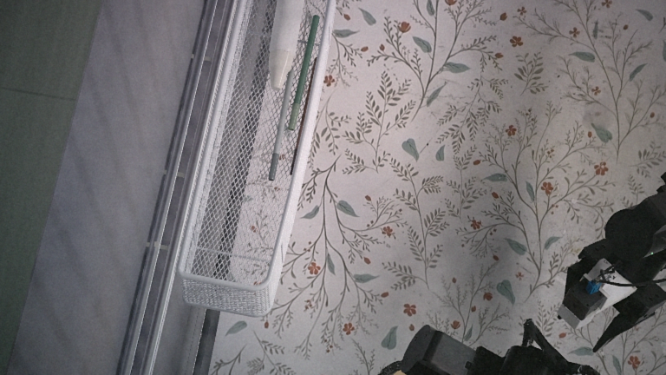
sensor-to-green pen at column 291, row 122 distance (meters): 1.93
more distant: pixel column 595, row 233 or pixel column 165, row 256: pixel column 595, row 233
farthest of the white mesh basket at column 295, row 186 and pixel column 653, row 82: pixel column 653, row 82
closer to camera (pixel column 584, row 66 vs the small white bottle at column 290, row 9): small white bottle at column 290, row 9
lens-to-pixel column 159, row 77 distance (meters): 1.66
